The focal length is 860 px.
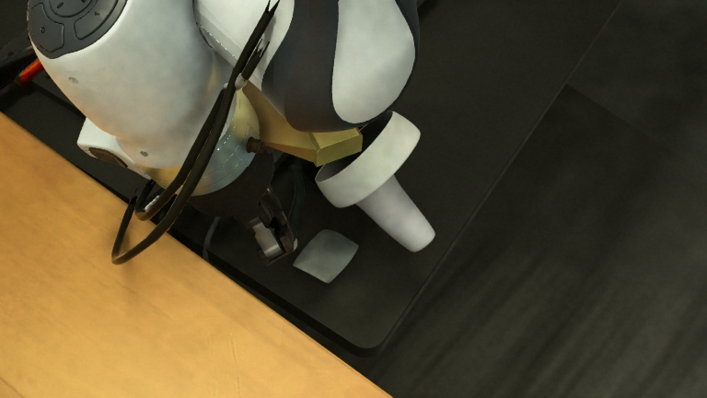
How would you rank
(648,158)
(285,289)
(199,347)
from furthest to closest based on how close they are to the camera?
(648,158), (285,289), (199,347)

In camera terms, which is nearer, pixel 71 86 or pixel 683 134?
pixel 71 86

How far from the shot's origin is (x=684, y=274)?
5.317 feet

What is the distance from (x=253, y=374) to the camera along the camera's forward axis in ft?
1.831

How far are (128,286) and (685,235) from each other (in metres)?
1.343

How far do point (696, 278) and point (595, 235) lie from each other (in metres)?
0.200

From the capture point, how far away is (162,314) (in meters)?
0.578

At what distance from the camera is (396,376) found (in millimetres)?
1483

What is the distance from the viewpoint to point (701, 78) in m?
1.890

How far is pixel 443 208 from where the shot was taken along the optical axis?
0.818m

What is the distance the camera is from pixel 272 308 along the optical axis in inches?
60.69

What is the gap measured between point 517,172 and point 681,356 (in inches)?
18.24

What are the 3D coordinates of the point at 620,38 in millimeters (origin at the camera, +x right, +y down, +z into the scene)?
(603, -364, 1945)

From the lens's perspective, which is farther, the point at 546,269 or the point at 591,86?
the point at 591,86

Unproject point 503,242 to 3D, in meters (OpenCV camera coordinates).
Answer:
(0.285, 0.083, 1.639)

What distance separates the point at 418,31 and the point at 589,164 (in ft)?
4.385

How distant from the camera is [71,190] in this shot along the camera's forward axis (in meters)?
0.628
